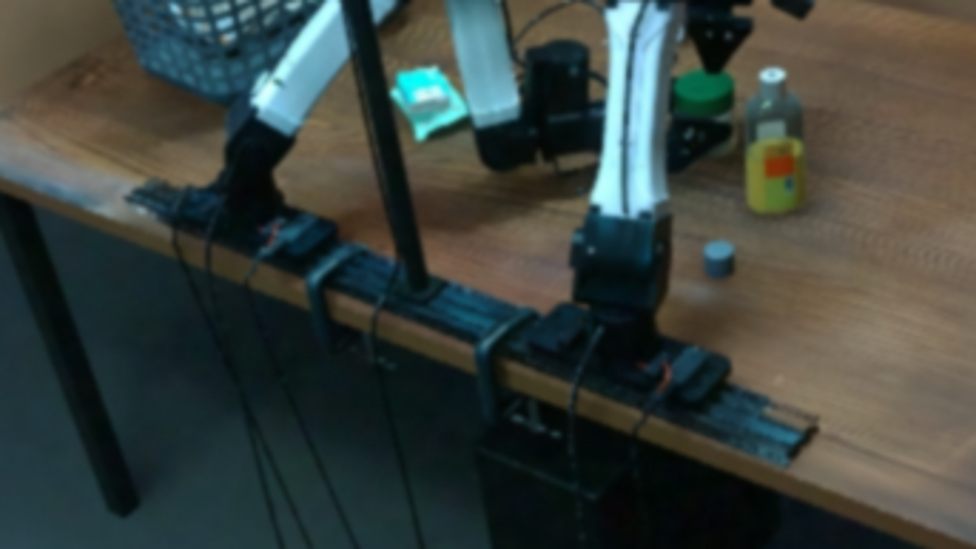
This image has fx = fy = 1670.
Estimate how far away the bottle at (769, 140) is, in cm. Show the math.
Actual span ≈ 5.8 cm
Edges: (745, 140), (801, 140)
Apparent span = 801 - 745 = 56 px
Distance = focal length * actual span / apparent span = 1670 * 5.8 / 56 = 173.0 cm
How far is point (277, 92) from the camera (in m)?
1.764
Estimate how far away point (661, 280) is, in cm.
153.8
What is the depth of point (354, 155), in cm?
203.1
